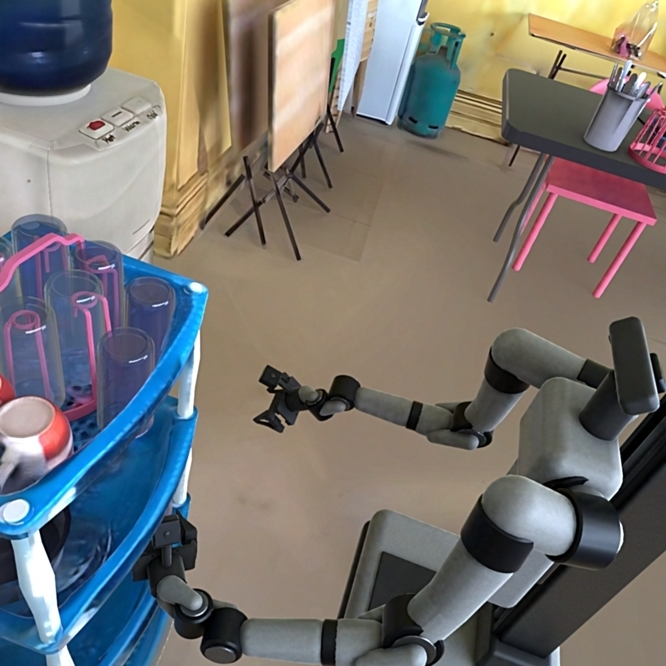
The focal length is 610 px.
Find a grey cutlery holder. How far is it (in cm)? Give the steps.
Position in the image: (618, 114)
Opposite edges: (603, 149), (627, 94)
Size in pixels = √((627 − 603)² + (149 − 94)²) = 60 px
Actual size ≈ 18.8 cm
Depth = focal length × actual size / size in pixels = 610 × 18.8 / 60 = 191.1 cm
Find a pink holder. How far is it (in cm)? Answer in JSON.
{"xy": [11, 266], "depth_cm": 66.0}
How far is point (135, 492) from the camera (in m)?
0.954
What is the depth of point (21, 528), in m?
0.539
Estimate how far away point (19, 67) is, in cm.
83.0
